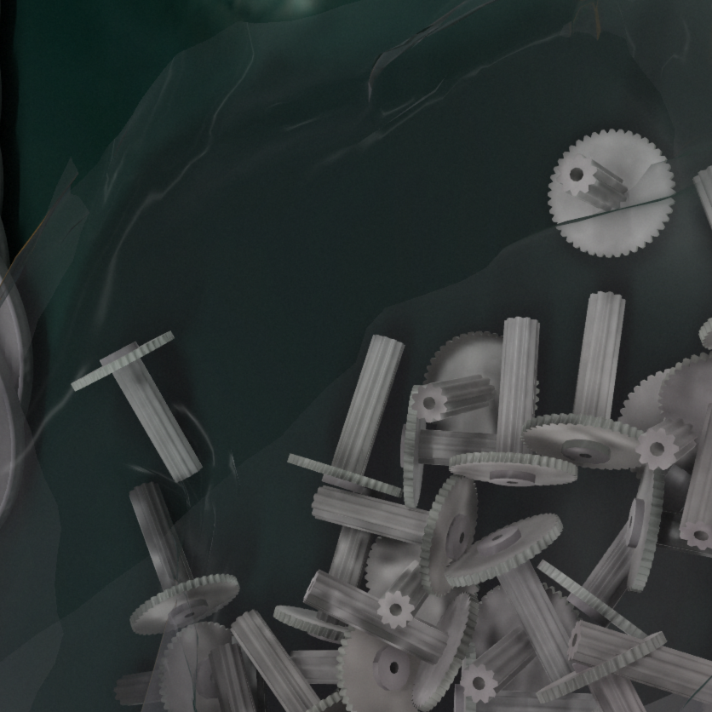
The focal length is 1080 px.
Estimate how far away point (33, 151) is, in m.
0.222
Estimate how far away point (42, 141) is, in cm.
22.1
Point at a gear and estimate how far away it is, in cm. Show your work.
Location: (158, 412)
Edge pixels: (117, 350), (184, 479)
Size in the image = √((184 − 117)² + (479 − 350)²) = 145 px
True size ≈ 2.7 cm
Depth = focal length × true size / size in the image = 1080 × 2.7 / 145 = 20.1 cm
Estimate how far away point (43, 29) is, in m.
0.220
